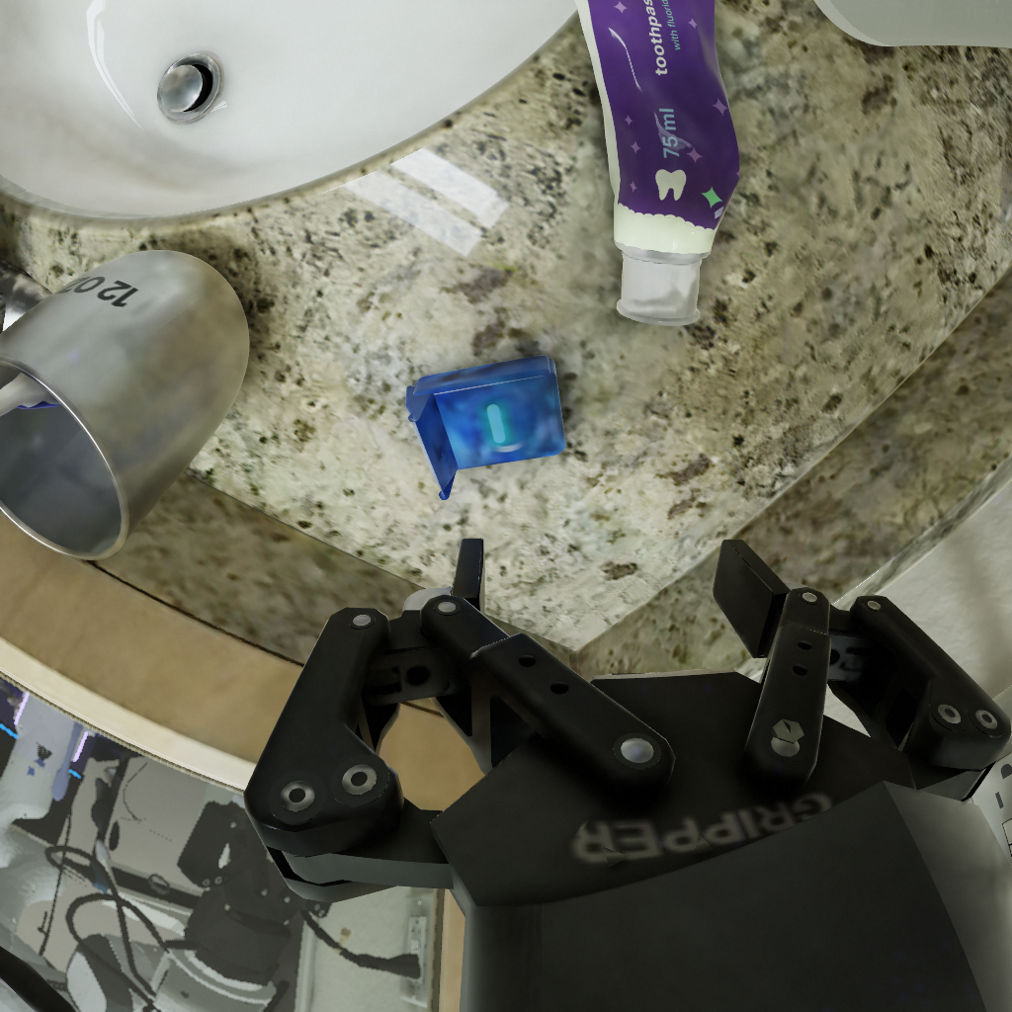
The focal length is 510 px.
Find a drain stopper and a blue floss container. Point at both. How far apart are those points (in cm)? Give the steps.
Drain stopper: pixel (182, 90), depth ≈ 21.4 cm
Blue floss container: pixel (442, 418), depth ≈ 20.8 cm
Difference in the image plane ≈ 30.8 cm
Depth difference = 21.4 − 20.8 = 0.6 cm
Distance = √(difference in the image plane² + depth difference²) = √(30.8² + 0.6²) = 30.8 cm
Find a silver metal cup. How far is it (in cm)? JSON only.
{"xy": [123, 448], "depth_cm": 11.2}
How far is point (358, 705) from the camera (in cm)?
8.8
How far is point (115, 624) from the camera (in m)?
0.175
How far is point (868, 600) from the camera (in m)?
0.109
